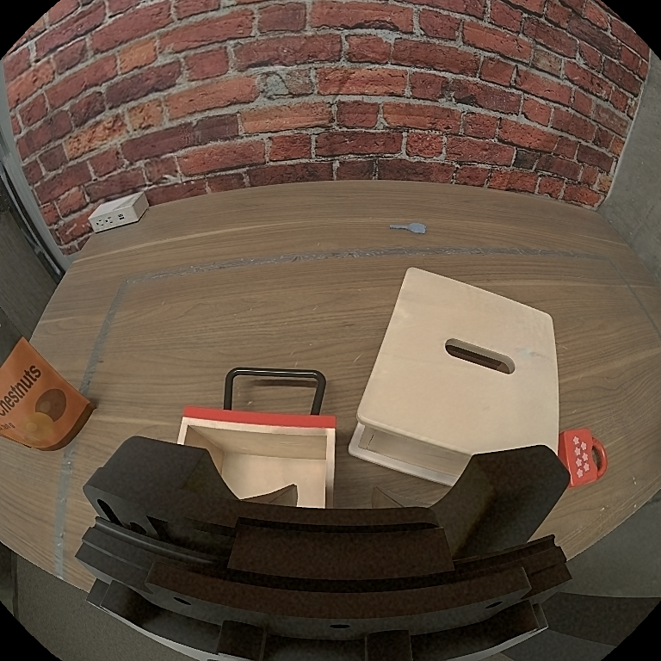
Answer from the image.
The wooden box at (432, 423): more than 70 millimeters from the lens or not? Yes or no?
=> Yes.
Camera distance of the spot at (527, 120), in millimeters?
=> 461 millimeters or so.
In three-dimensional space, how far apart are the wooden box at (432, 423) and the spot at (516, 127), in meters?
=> Just about 0.723 meters.
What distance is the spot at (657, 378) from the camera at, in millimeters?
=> 285 millimeters or so.
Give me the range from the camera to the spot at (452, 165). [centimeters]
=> Approximately 57.1 centimeters.
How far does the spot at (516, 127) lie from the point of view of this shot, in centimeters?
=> 47.8 centimeters, roughly.
